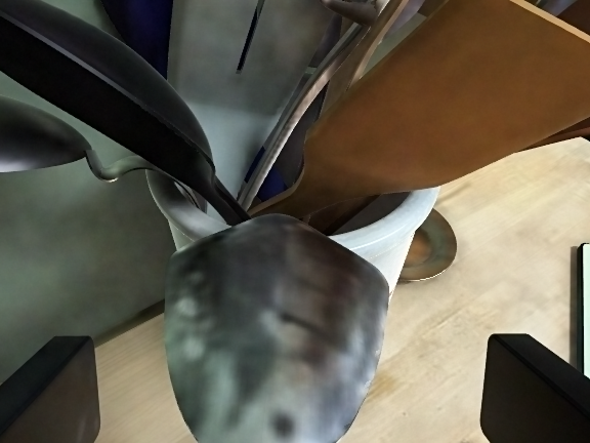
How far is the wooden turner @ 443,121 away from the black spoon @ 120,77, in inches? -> 3.6 inches
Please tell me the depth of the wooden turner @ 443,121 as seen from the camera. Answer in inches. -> 5.2 inches
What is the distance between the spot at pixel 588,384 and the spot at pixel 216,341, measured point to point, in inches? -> 2.5 inches
